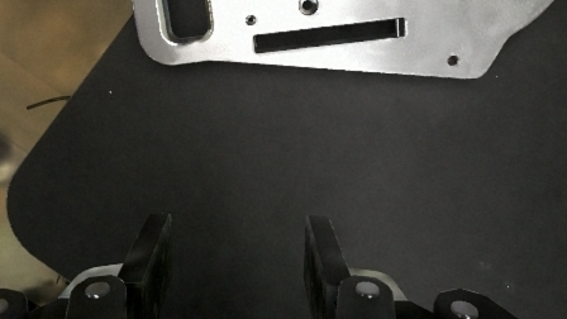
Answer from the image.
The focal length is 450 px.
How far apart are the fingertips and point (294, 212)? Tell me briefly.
approx 8.1 in
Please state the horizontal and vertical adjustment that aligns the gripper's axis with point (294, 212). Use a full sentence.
It's 1.4 in right and 2.9 in down in the gripper's frame.
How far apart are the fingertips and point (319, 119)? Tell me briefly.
approx 7.6 in
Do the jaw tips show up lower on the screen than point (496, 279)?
No.
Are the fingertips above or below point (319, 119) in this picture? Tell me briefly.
In the picture, the fingertips are below point (319, 119).
